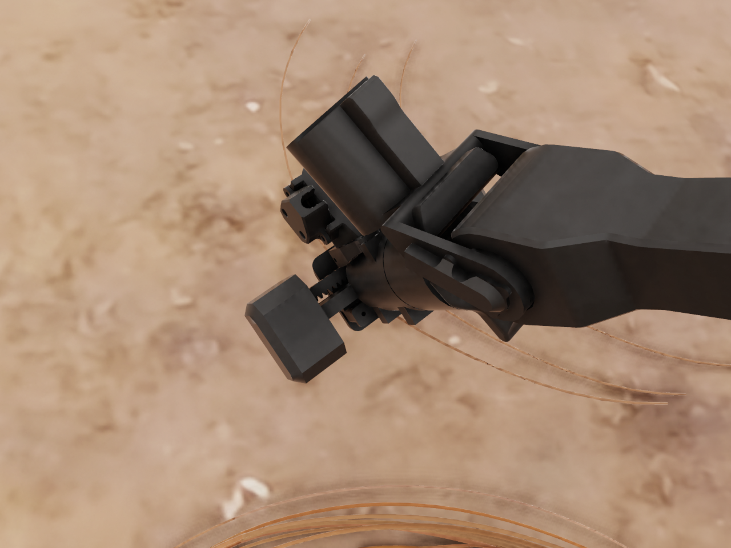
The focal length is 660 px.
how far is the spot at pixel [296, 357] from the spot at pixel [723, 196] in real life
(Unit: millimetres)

about 260 mm

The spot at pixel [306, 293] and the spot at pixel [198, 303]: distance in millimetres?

about 192 mm

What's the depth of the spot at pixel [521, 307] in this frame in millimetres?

about 274 mm

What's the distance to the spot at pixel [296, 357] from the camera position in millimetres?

about 411 mm

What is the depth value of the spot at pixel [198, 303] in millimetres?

about 573 mm

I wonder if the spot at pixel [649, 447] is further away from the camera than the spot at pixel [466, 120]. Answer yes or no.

no

